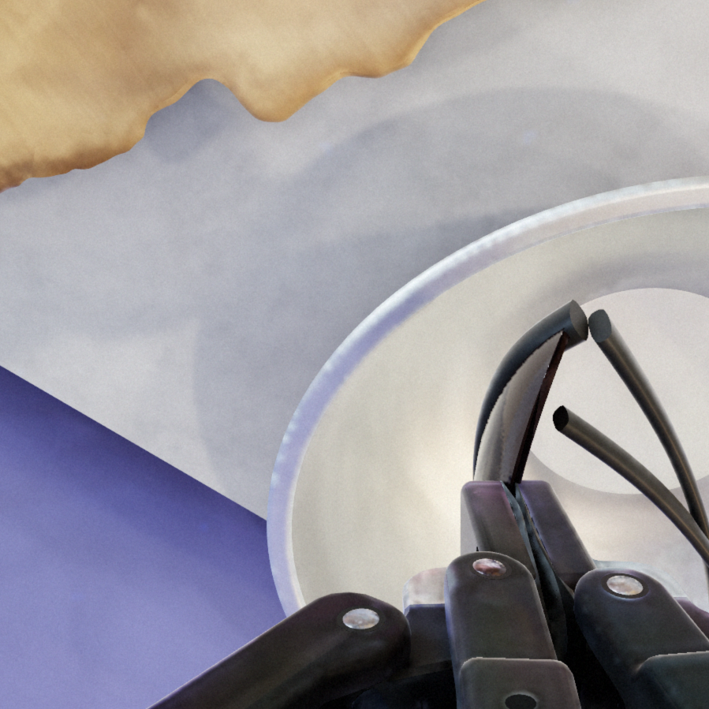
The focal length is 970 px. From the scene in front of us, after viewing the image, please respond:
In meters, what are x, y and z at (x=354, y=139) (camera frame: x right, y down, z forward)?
(0.000, -0.057, 0.259)

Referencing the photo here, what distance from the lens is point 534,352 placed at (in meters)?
0.175

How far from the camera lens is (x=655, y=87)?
0.243 m

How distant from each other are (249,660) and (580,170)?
0.599 feet

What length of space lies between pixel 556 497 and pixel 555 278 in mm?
118

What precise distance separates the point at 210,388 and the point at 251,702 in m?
0.210

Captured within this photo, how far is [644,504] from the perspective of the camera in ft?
1.008

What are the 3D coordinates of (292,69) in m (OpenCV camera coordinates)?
(-0.013, -0.060, 0.206)

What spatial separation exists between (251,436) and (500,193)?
11.4 cm

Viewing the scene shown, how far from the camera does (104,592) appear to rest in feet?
0.979

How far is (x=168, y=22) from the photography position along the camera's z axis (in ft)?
0.699

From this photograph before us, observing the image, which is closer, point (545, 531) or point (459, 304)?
point (545, 531)

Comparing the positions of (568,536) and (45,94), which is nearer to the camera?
(568,536)

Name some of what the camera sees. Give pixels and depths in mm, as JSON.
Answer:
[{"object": "dark sunglasses", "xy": [505, 422], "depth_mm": 171}]

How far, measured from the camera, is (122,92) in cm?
21.7

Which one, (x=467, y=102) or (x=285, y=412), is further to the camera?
(x=285, y=412)

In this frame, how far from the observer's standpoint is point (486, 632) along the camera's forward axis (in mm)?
112

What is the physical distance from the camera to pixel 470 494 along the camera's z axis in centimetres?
16.1
